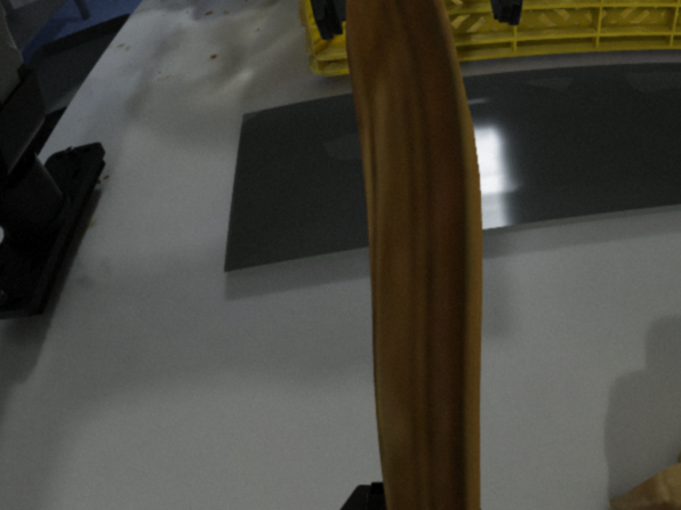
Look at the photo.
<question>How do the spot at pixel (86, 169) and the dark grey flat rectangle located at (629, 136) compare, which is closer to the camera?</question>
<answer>The dark grey flat rectangle located at (629, 136) is closest.</answer>
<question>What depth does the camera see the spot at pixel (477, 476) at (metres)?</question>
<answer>Maybe 0.046 m.</answer>
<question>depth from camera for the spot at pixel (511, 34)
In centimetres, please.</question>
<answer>It's roughly 54.5 cm from the lens.</answer>
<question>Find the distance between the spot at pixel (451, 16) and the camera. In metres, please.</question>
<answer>About 0.536 m.</answer>
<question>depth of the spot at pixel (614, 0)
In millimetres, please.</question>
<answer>Estimated at 509 mm.</answer>
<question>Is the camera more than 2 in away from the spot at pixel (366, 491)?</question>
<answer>Yes.</answer>
